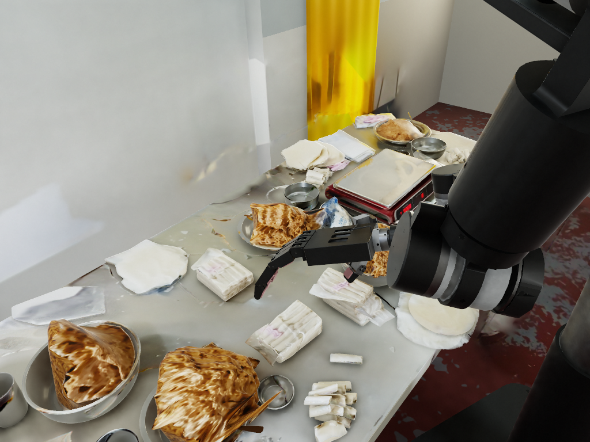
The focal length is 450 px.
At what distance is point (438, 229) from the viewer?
1.634ft

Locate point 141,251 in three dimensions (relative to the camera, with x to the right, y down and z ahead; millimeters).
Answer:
(-491, 99, 1440)

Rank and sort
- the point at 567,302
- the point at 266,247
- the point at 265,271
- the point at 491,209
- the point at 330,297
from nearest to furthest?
1. the point at 491,209
2. the point at 265,271
3. the point at 330,297
4. the point at 266,247
5. the point at 567,302

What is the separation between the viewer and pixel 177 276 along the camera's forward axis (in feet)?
4.378

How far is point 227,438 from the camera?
36.59 inches

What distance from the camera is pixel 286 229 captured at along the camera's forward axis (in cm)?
141.0

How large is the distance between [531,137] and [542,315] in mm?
2268

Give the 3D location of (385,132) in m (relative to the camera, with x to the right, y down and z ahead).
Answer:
(0.411, -0.403, 2.039)

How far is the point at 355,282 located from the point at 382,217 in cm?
35.1

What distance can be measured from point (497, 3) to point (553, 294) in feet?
7.929

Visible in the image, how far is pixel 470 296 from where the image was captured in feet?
1.655

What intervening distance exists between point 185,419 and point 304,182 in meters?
1.040

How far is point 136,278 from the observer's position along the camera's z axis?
1.334 meters

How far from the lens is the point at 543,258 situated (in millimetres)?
504

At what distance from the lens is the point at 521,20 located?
36.5 centimetres

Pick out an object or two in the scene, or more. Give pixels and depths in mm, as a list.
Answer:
- roll (340, 359): 1075 mm
- translucent plastic sheet (62, 307): 1254 mm

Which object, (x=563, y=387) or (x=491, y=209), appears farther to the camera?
(x=563, y=387)

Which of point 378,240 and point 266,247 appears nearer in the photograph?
point 378,240
